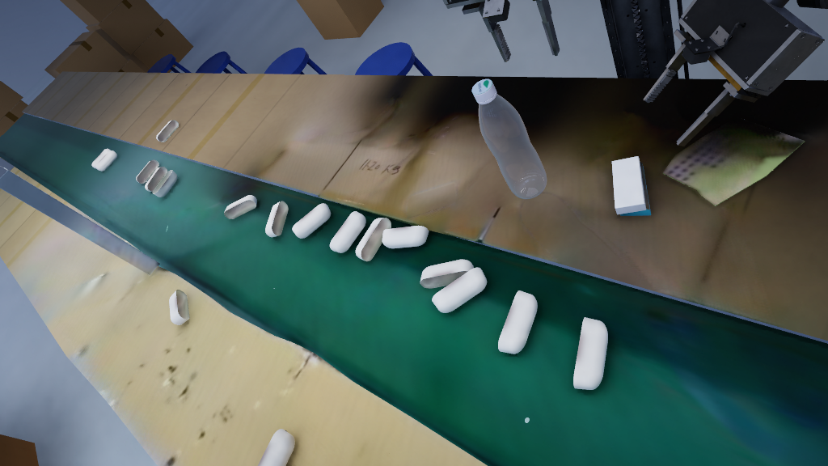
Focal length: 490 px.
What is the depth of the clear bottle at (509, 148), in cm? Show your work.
Real size ≈ 6.9 cm
Edges: (494, 156), (529, 139)
Size in the image = √((529 − 494)² + (156 − 139)²) = 39 px
Distance = focal length × real size / size in the image = 490 × 6.9 / 39 = 86.7 cm
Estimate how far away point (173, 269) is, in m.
1.493
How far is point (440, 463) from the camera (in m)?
0.756
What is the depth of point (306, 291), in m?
1.151
